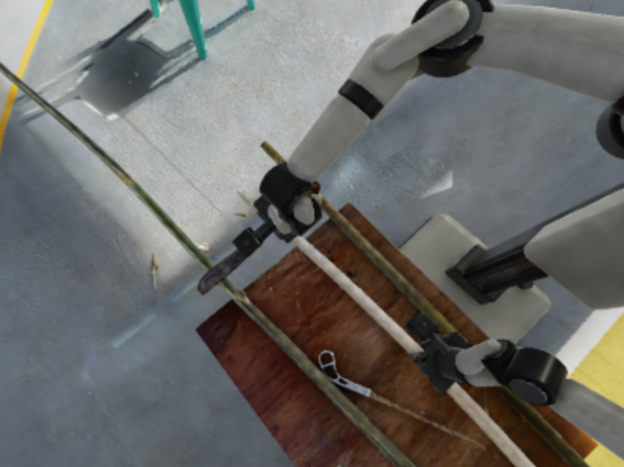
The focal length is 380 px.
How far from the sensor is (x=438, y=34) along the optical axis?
1.569 ft

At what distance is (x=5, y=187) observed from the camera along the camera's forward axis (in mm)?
1637

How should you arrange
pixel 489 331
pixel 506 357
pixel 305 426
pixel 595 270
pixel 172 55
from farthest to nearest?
1. pixel 172 55
2. pixel 489 331
3. pixel 305 426
4. pixel 595 270
5. pixel 506 357

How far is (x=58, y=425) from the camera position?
138.0cm

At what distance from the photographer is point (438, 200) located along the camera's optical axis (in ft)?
5.87

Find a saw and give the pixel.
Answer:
[472, 443]

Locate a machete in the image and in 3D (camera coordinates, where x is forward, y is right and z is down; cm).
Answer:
[210,278], at (83.5, -24.0, 10.0)

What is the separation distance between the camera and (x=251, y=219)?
1696 mm

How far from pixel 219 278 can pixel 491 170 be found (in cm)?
143.1

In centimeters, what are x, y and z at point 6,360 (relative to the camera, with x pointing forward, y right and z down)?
(142.3, -132.7, 55.1)

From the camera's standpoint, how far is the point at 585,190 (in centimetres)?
184.9

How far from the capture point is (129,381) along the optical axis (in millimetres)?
1455

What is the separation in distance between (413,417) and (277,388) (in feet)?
0.95

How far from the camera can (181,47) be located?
1.94 meters

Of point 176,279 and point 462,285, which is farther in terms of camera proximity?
point 176,279

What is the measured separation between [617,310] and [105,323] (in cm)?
200.1

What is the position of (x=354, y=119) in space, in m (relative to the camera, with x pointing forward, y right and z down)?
(0.533, 0.046, -0.154)

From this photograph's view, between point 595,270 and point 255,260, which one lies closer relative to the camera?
point 595,270

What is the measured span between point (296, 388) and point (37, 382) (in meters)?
1.27
